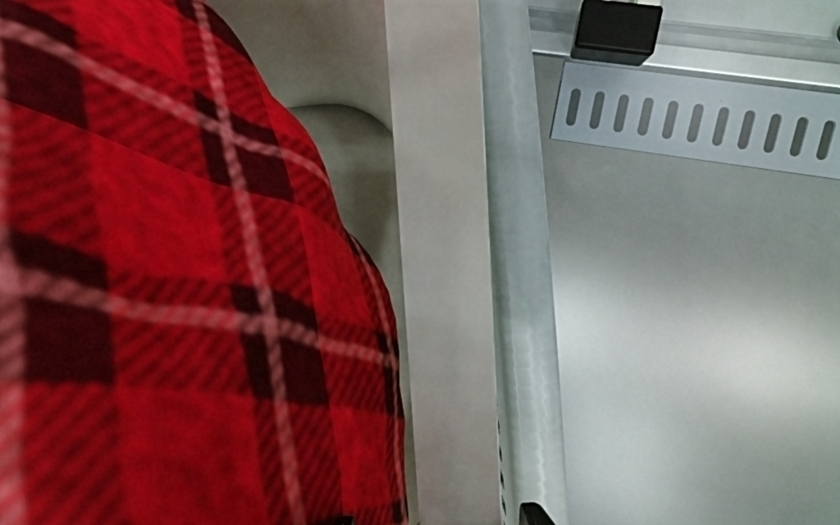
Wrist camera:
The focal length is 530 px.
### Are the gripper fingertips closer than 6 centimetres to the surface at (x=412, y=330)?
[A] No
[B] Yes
B

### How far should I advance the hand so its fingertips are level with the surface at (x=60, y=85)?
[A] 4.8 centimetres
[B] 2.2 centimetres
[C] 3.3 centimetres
B

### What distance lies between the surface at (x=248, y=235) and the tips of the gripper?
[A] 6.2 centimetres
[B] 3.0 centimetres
A

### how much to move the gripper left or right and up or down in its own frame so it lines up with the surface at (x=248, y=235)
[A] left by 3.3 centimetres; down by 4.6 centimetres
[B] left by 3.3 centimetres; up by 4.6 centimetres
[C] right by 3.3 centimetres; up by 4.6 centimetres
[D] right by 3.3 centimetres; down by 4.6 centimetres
B

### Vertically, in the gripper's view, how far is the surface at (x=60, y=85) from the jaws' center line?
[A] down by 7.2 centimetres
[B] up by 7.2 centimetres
B

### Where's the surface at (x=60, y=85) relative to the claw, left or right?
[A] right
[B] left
B

